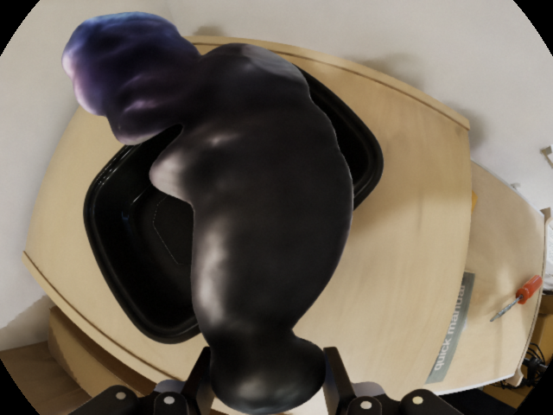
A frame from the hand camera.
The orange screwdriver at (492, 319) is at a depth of 6.4 in.
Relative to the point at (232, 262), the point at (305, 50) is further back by 4.9 in.
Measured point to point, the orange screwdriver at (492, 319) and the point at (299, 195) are 13.4 in apart.
